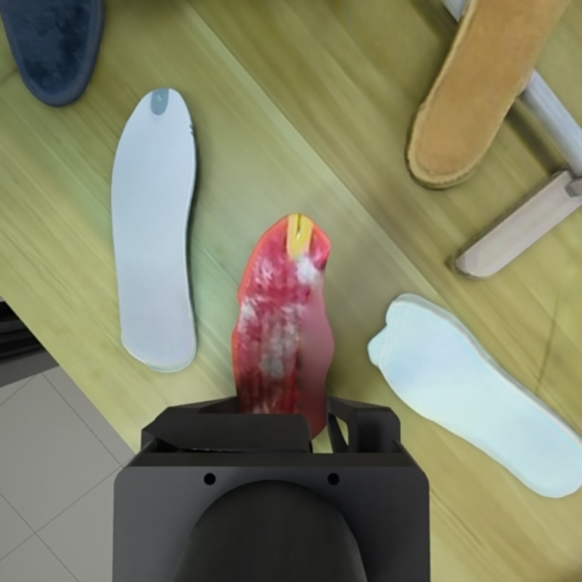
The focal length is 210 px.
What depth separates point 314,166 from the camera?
0.566 ft

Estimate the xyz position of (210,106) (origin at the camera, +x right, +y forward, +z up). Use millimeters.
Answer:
(-68, 172, 155)

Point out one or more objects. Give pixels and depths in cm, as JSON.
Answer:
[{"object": "red insole", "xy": [292, 268], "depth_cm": 13.7}, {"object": "white insole", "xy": [461, 393], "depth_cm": 17.7}, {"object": "tan insole", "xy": [458, 148], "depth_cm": 15.6}, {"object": "wooden drying rack", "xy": [541, 203], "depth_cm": 15.8}]

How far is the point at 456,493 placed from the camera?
7.35 inches

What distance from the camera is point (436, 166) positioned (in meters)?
0.16

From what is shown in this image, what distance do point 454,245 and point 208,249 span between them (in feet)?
0.69

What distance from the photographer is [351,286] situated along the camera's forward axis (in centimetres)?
17.8

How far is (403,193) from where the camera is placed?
6.76 inches

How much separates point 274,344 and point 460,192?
0.643 ft

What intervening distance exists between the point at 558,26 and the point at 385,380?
0.31 meters

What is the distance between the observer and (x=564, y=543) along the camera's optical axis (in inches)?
7.34

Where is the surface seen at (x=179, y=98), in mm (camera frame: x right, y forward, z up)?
(-87, 161, 151)

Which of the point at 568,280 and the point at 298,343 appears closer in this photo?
the point at 298,343

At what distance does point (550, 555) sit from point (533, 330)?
0.21 m

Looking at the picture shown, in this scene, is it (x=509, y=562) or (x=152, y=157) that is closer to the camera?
(x=152, y=157)

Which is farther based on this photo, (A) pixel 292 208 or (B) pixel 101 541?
(B) pixel 101 541

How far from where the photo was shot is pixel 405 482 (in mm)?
66

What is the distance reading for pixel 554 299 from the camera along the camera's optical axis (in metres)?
0.17
